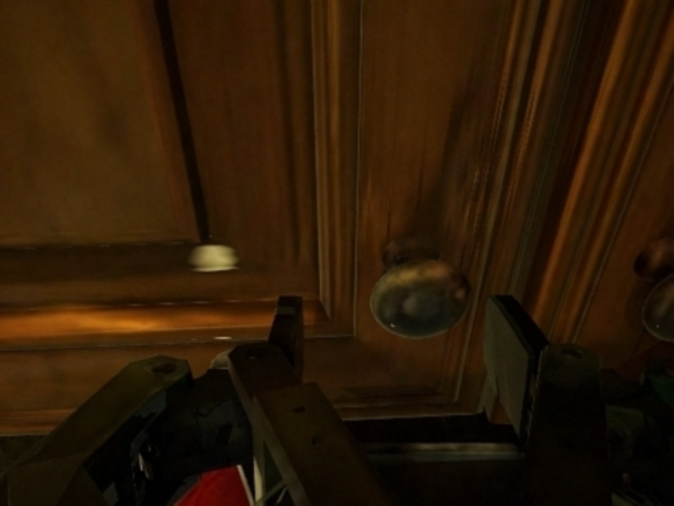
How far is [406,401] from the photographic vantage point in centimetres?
24.3

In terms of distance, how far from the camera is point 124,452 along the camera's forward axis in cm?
10.3

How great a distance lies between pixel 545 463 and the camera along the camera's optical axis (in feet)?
0.287

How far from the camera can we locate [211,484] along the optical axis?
0.495m

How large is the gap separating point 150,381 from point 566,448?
75 mm

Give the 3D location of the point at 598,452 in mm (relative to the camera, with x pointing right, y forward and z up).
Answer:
(39, 90, -30)

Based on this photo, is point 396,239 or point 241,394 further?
point 396,239

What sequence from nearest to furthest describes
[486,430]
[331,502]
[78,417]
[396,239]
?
1. [331,502]
2. [78,417]
3. [396,239]
4. [486,430]

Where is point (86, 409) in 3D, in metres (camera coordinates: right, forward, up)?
(-0.045, 0.107, -0.028)

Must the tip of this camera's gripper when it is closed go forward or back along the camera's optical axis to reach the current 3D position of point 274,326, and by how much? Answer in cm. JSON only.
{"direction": "back", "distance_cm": 2.7}

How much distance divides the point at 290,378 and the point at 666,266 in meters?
0.126

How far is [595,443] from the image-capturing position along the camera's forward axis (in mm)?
92

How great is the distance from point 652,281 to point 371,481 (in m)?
0.147

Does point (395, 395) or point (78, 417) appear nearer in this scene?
point (78, 417)

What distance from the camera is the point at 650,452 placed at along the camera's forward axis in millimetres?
123

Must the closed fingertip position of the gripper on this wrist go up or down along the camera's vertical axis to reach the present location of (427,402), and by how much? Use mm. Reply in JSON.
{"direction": "down", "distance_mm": 40}

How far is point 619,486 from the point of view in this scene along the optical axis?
732mm

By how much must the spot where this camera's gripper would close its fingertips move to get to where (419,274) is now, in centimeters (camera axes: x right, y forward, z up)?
(0.6, -1.0, 1.4)

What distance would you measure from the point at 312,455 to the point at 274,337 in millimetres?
55

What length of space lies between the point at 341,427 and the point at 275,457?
1.1 cm

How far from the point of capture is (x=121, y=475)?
4.05 inches

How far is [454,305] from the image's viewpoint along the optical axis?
172 mm

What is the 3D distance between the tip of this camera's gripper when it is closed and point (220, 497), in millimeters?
372

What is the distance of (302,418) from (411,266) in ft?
0.254

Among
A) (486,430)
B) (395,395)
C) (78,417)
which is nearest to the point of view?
(78,417)

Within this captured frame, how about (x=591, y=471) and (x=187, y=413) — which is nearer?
(x=591, y=471)

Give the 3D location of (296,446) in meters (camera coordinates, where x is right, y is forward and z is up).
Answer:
(-0.006, 0.091, -0.029)
